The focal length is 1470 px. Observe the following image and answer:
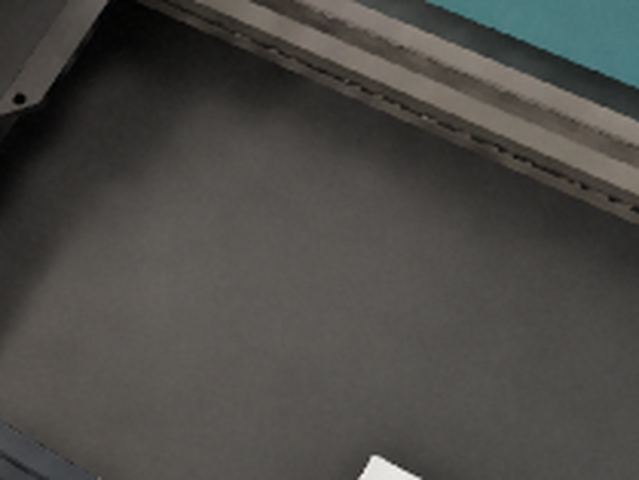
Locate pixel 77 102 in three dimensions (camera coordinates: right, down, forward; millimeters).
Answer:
(-73, -41, 439)

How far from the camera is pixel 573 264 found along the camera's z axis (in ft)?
1.308

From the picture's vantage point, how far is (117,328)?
41.0cm

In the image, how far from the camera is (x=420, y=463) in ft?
1.263

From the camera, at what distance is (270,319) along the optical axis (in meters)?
0.405

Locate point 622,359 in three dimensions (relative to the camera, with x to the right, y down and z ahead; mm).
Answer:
(79, 31, 387)

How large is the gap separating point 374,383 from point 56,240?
0.102 meters

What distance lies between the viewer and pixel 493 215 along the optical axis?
0.407 m

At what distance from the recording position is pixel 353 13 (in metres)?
0.414

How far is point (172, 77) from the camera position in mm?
437

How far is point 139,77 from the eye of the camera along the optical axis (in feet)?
1.440

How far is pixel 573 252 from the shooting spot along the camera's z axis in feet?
1.312

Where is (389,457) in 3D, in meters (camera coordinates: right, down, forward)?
(0.018, 0.056, 0.387)
